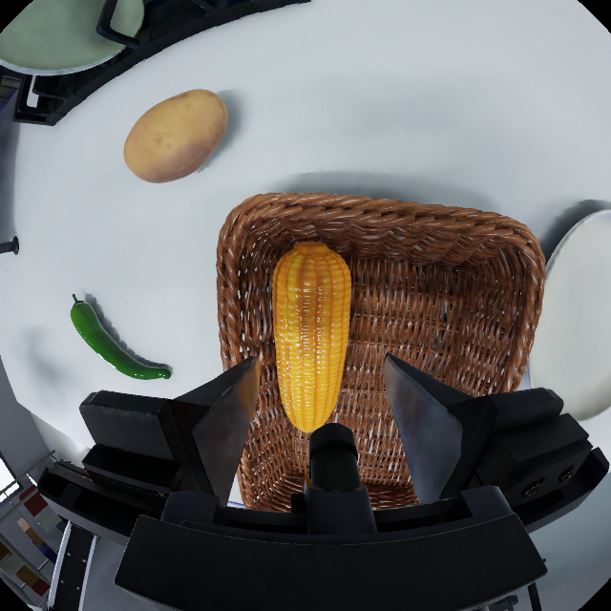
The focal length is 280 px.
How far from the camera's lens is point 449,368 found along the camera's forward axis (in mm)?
193

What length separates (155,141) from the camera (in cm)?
15.2

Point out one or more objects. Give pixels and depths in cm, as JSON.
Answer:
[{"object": "orange yellow corn", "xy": [324, 281], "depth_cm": 14.9}, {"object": "brown potato", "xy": [174, 127], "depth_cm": 14.7}, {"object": "green vegetable", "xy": [104, 347], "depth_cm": 25.9}]

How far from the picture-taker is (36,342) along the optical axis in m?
0.354

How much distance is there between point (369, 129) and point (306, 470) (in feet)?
1.012

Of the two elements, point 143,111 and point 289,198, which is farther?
point 143,111

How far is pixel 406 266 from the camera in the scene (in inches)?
7.18

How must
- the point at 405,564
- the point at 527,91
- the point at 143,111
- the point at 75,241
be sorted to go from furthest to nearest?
the point at 75,241
the point at 143,111
the point at 527,91
the point at 405,564

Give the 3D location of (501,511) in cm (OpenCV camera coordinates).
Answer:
(2.9, 3.0, 2.6)

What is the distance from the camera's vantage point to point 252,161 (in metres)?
0.200

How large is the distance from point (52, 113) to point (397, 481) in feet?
2.025

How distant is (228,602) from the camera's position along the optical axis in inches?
0.66

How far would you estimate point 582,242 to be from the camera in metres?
0.146

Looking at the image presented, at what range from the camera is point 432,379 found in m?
0.094

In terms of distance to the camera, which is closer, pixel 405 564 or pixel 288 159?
pixel 405 564

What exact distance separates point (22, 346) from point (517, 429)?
2.435ft

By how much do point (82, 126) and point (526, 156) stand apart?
47.6 centimetres

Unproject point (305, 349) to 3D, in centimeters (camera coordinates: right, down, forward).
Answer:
(0.0, 2.5, 16.0)
